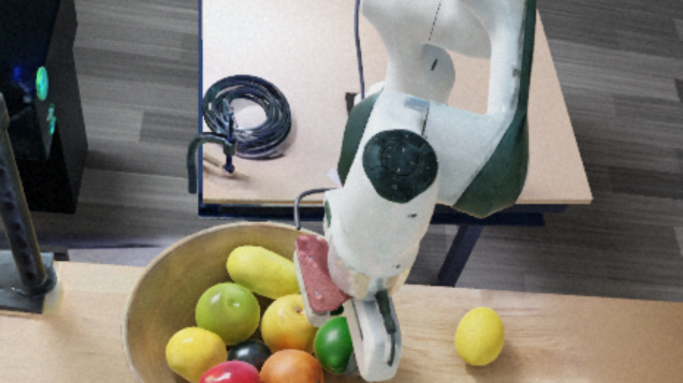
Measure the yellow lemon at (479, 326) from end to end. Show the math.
Actual size ~ 8.2 cm
Opposite edges: (479, 306), (479, 365)
Apparent size = 365 - 306 = 59 px
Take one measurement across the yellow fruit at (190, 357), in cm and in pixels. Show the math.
Actual size ~ 6.2 cm
Opposite edges: (176, 372), (214, 334)
Apparent size = sqrt((214 - 176)**2 + (372 - 334)**2) = 54 px
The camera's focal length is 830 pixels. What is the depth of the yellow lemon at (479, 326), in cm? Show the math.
Depth = focal length * actual size / apparent size = 830 * 8.2 / 59 = 115.4 cm
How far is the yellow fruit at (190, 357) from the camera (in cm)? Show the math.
Depth = focal length * actual size / apparent size = 830 * 6.2 / 54 = 95.3 cm
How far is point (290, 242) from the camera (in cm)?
108.1
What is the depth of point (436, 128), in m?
0.794
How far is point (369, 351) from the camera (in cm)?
84.5
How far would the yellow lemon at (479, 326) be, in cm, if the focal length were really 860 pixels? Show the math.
Depth = focal length * actual size / apparent size = 860 * 8.2 / 59 = 119.5 cm
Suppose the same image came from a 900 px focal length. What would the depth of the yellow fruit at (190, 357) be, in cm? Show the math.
Depth = focal length * actual size / apparent size = 900 * 6.2 / 54 = 103.3 cm
